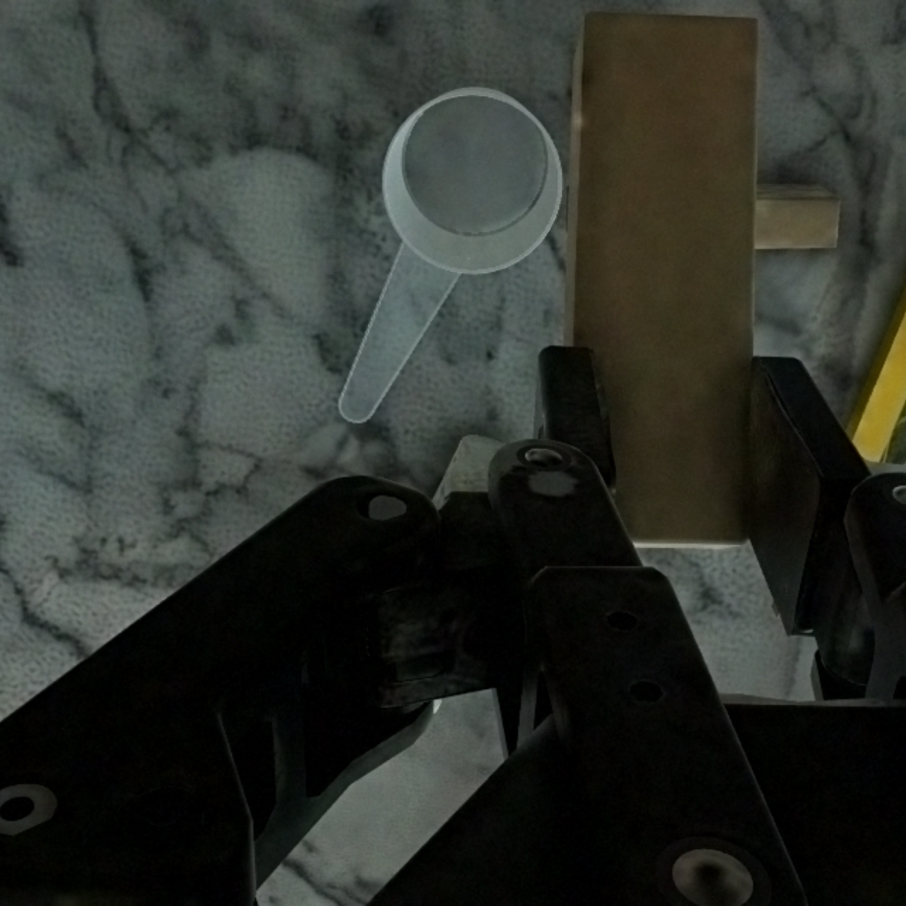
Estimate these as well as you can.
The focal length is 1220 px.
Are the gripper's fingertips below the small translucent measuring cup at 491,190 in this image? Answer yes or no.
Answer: Yes.
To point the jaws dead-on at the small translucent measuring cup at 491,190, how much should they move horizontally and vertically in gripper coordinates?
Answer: Left: 2.0cm and down: 2.5cm.
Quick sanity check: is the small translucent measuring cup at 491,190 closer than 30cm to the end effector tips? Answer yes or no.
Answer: Yes.
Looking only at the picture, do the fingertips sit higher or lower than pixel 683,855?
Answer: Higher.
